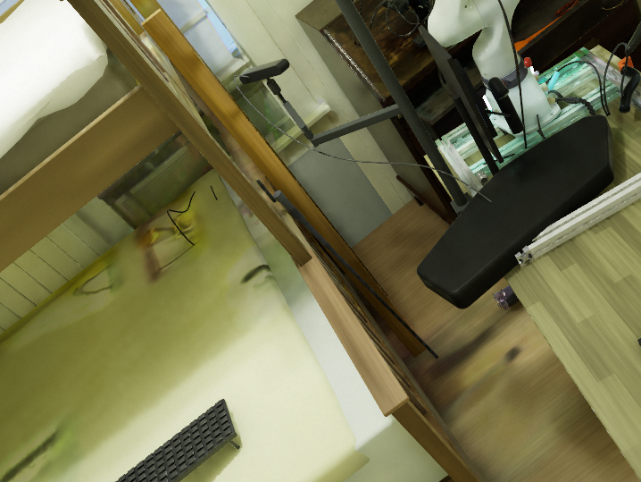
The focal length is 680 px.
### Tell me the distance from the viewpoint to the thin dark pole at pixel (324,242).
approx. 6.9 feet

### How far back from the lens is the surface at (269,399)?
approx. 5.5 feet

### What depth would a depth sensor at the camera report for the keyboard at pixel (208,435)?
approx. 5.3 feet

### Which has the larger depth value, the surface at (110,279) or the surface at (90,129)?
the surface at (110,279)

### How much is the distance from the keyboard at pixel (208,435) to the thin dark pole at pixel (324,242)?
approx. 2.3 feet

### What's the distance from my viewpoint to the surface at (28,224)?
approx. 4.9 feet

